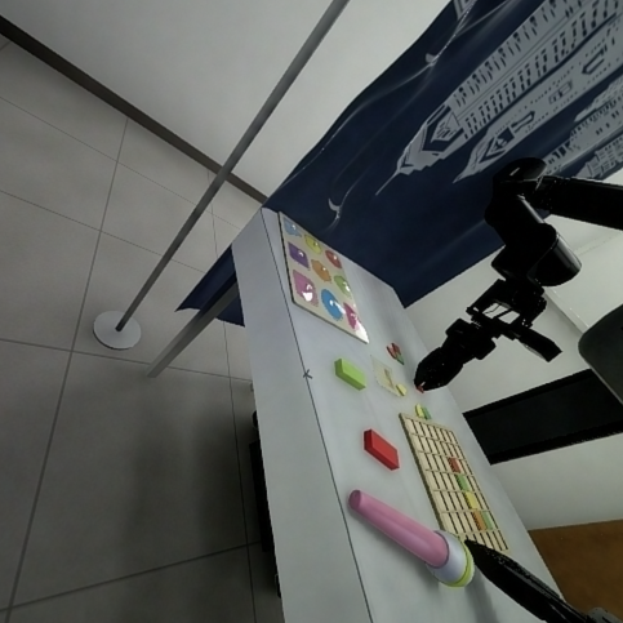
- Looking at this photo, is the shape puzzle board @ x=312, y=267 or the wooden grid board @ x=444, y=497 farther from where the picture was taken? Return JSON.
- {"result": "shape puzzle board"}
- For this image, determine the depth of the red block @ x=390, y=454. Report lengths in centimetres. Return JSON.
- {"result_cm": 43.0}
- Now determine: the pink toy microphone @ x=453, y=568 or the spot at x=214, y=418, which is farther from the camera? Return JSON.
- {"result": "spot at x=214, y=418"}
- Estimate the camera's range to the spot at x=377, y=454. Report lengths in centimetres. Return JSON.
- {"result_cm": 41.7}
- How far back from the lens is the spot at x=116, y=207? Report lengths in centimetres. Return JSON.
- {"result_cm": 129.6}
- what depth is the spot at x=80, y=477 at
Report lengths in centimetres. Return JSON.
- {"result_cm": 67.5}
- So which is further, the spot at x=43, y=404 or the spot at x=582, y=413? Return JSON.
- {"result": "spot at x=582, y=413"}
